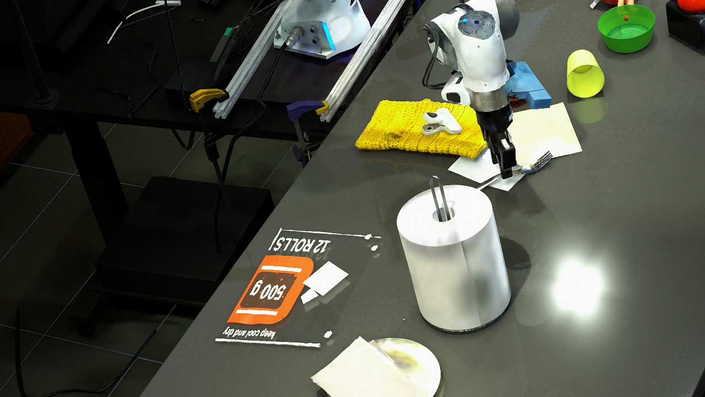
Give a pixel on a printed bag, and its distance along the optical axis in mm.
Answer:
(292, 297), 3524 mm

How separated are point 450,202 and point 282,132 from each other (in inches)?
33.39

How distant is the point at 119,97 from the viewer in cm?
429.6

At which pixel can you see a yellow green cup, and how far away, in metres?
(585, 85), 3.842 metres

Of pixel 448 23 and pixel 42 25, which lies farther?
pixel 42 25

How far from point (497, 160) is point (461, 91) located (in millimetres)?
214

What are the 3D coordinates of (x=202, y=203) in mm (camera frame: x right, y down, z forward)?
(-396, 14, 4950)

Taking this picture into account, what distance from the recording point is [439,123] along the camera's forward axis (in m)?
3.774

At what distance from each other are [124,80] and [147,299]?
29.07 inches

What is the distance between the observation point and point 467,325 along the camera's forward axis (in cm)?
335.1

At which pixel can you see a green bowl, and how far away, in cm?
(641,16), 394.0 cm

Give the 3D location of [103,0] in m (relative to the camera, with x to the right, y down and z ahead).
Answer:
(-0.597, -0.474, 4.507)

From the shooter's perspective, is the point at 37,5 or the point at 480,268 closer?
the point at 480,268

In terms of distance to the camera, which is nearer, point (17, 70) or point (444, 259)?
point (444, 259)

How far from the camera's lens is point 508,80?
11.464 feet

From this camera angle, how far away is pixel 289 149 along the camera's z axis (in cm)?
540.1

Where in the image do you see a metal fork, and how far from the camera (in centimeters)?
(536, 167), 367.0 centimeters

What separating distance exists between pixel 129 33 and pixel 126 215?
65.7 centimetres

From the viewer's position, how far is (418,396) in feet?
10.626

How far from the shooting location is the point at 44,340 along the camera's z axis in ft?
16.375

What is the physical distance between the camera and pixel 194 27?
4456 mm
